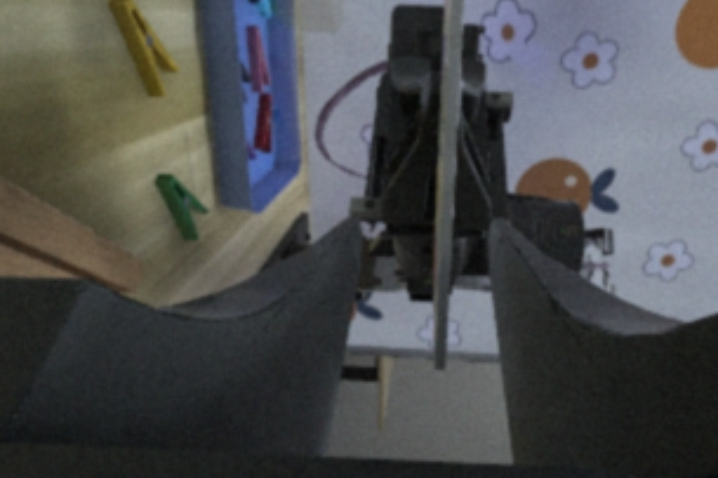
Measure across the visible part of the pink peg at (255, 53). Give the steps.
True span ≈ 7.1 cm
Endpoints: (251, 26), (262, 91)
Apparent span = √((262 - 251)² + (91 - 26)²) = 66 px
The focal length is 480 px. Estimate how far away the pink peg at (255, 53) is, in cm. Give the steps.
Distance = focal length · true span / apparent span = 480 · 7.1 / 66 = 51.6 cm
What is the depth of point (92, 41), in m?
0.298
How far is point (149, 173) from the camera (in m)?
0.364
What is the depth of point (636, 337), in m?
0.051
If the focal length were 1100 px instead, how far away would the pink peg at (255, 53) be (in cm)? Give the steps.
Distance = focal length · true span / apparent span = 1100 · 7.1 / 66 = 118.3 cm
